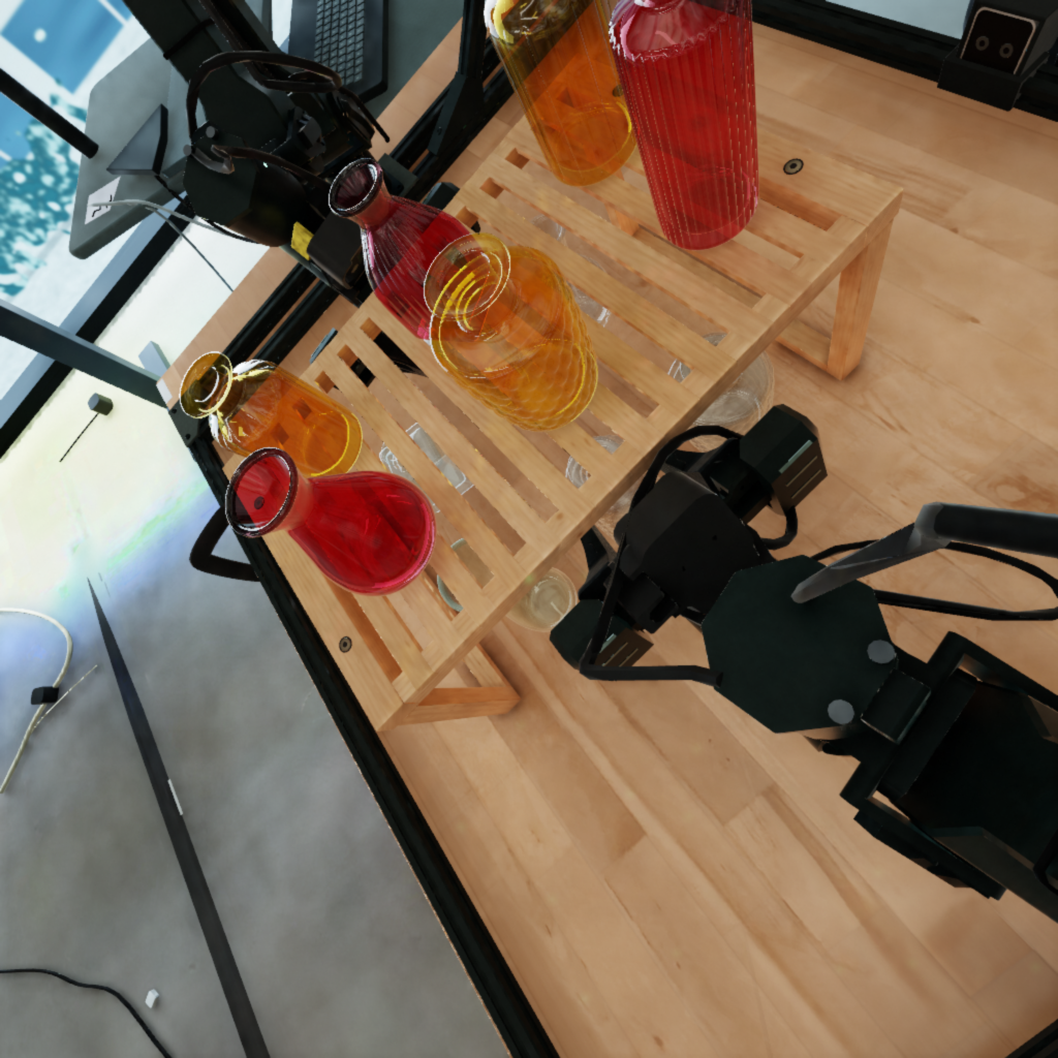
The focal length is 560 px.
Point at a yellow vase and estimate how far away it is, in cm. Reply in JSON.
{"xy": [488, 341], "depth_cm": 25.4}
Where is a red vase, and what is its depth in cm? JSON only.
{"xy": [699, 191], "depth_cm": 26.9}
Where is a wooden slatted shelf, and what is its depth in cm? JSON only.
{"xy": [853, 232], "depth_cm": 27.9}
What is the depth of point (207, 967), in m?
1.419
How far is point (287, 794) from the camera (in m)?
1.448
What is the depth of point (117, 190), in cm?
107.4
